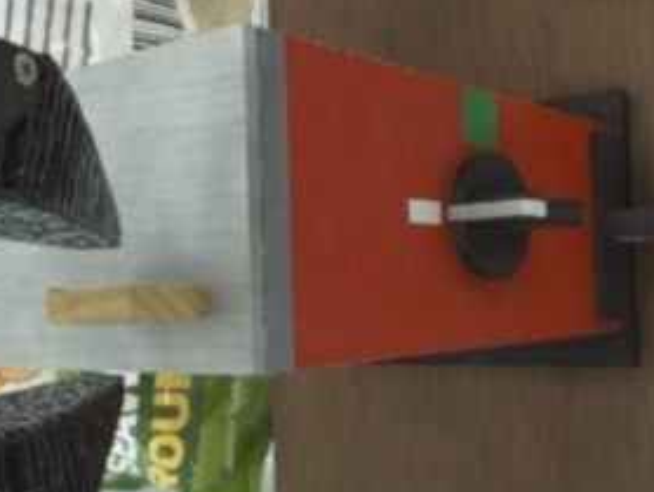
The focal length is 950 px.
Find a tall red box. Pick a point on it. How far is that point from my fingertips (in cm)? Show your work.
Where the fingertips would meet: at (103, 311), depth ~ 20.2 cm
Tall red box: at (229, 260), depth ~ 20.6 cm
Ahead = object depth - fingertip depth = 20.6 - 20.2 = 0.4 cm
Right of the fingertips ~ 2.6 cm
Down from the fingertips ~ -1.1 cm
Straight-line distance = sqrt(ahead**2 + right**2 + down**2) = sqrt(0.4**2 + 2.6**2 + (-1.1)**2) = 2.9 cm
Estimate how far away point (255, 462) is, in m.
0.480
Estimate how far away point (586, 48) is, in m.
0.370
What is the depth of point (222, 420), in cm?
46.0
